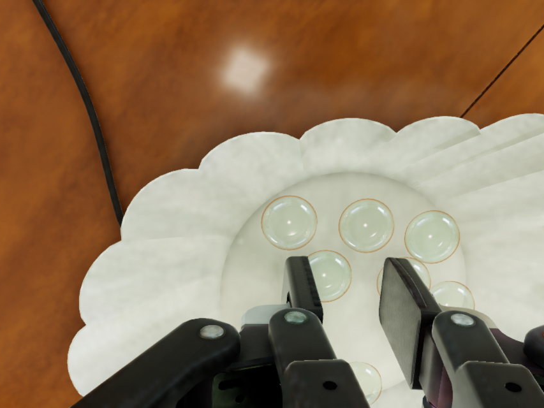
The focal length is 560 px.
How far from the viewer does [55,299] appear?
0.186m

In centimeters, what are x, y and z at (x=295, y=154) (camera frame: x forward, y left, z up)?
(14.1, -0.6, 1.3)

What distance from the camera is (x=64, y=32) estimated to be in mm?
163

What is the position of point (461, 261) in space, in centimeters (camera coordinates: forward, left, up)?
(18.8, -6.4, -1.9)

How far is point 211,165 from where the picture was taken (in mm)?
131

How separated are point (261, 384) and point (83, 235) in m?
0.092

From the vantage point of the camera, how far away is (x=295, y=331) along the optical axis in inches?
4.53

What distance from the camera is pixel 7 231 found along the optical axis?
179 millimetres

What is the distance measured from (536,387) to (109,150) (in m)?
0.133

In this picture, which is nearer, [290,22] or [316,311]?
[316,311]

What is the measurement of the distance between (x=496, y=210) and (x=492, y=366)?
0.271 ft

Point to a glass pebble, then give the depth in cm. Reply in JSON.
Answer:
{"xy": [366, 225], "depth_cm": 17.2}

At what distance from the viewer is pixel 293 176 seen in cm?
17.1

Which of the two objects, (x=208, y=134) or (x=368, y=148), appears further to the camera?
(x=208, y=134)

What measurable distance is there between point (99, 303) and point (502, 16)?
0.143m

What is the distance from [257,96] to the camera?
0.561 ft

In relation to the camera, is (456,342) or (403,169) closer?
(456,342)

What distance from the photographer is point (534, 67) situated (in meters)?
0.173

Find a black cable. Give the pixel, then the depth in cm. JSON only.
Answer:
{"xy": [57, 38], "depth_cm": 16.0}
